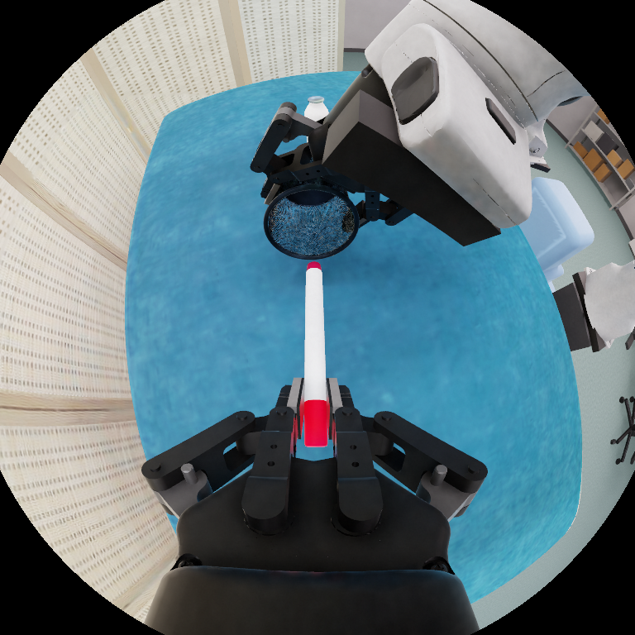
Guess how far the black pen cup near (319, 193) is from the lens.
281 millimetres
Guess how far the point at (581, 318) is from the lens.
286 millimetres
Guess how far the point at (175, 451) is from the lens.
74 millimetres
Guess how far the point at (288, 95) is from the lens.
452 millimetres
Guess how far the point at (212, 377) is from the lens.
273 millimetres
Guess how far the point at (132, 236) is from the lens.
338 millimetres
